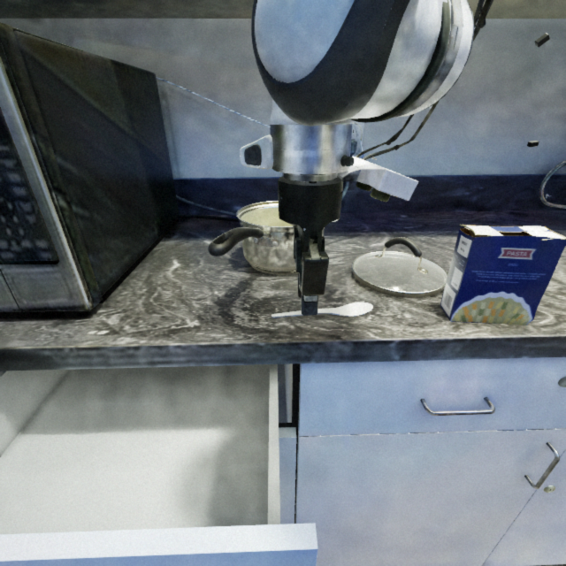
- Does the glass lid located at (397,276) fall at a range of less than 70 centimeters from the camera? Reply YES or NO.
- YES
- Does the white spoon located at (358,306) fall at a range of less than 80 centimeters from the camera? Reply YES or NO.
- YES
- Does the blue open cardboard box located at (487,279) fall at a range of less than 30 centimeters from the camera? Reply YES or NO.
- NO
